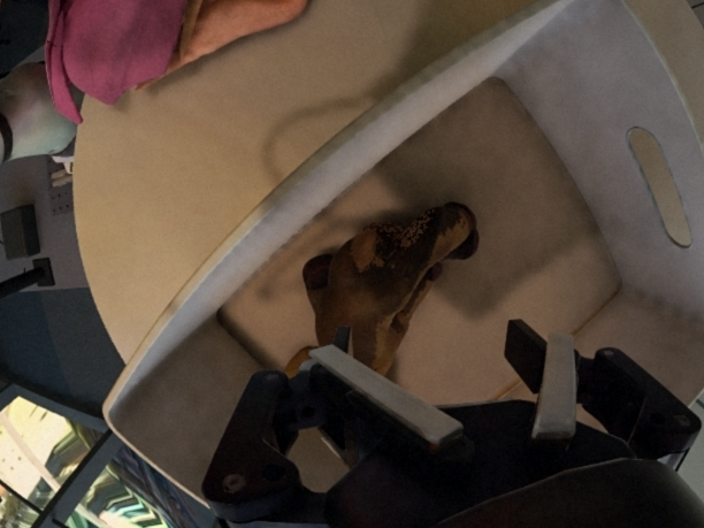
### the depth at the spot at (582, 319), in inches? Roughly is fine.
The range from the camera to the spot at (582, 319) is 11 in.

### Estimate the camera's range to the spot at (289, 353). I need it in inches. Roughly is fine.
The spot at (289, 353) sits 12 in from the camera.

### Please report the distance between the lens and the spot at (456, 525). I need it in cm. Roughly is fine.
The spot at (456, 525) lies at roughly 3 cm from the camera.

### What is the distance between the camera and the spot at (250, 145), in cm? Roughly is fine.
The camera is separated from the spot at (250, 145) by 26 cm.

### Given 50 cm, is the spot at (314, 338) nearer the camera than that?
yes

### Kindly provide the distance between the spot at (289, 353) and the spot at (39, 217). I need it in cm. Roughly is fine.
Between the spot at (289, 353) and the spot at (39, 217), the distance is 69 cm.

